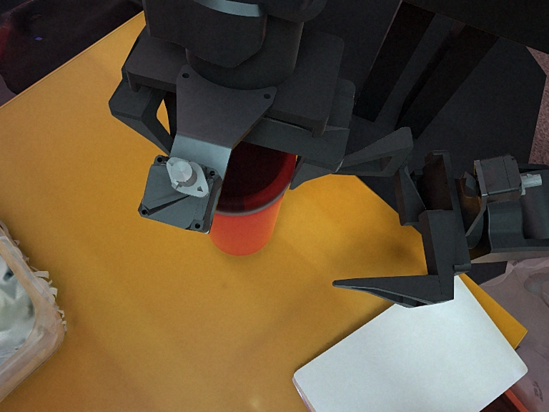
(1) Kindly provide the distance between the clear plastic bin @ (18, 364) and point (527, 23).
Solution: 53 centimetres
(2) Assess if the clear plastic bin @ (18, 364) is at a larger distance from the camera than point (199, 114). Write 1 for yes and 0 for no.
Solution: 1
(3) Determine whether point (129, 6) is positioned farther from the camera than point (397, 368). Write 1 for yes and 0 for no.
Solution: 1
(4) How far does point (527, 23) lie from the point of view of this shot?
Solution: 41 centimetres
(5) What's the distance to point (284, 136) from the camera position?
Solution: 22 centimetres
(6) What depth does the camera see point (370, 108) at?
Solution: 83 centimetres
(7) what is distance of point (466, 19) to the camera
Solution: 44 centimetres
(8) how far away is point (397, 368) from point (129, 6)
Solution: 60 centimetres
